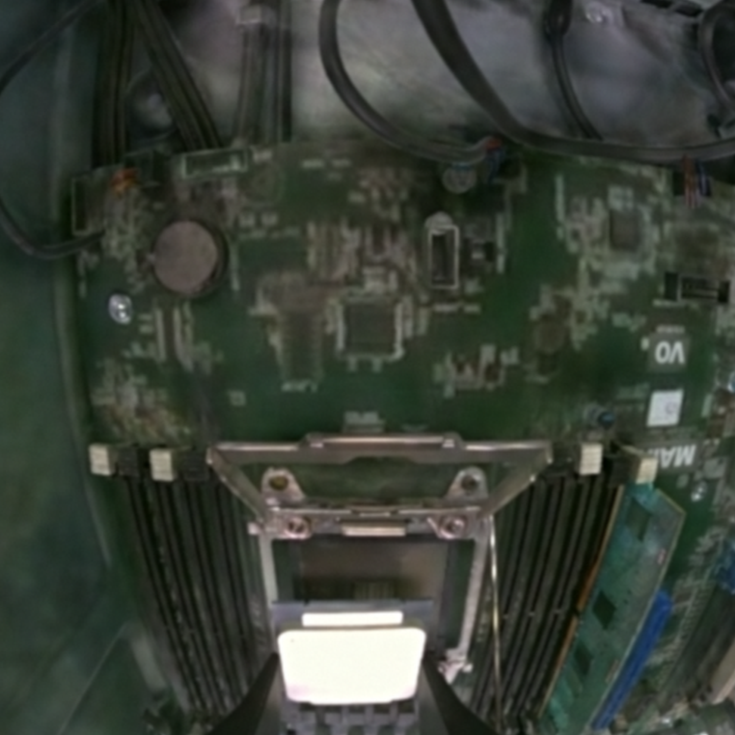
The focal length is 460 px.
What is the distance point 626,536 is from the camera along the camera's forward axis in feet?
0.39

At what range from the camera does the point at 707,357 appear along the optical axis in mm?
123

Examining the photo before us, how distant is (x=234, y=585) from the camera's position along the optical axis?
0.453 feet

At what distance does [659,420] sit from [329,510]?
0.11m

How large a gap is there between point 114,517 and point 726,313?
8.67 inches

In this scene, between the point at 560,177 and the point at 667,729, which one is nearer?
the point at 560,177

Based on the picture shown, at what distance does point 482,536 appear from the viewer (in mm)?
136

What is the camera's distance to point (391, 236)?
0.382ft

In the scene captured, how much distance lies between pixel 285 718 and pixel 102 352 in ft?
0.57

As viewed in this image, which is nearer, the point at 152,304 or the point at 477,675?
the point at 152,304

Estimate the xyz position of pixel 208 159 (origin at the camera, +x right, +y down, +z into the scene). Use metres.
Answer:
(-0.042, -0.056, 0.110)

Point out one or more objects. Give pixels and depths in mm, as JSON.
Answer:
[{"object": "green ram stick", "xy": [638, 544], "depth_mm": 111}, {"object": "silver cpu", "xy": [340, 645], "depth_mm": 113}]

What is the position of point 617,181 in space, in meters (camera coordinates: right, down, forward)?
(0.073, -0.053, 0.112)

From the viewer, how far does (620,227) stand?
0.11m

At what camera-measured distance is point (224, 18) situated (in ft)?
0.35

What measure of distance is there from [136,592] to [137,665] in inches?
1.40

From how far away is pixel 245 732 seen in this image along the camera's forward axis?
0.263 ft

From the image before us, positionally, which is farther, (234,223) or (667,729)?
(667,729)
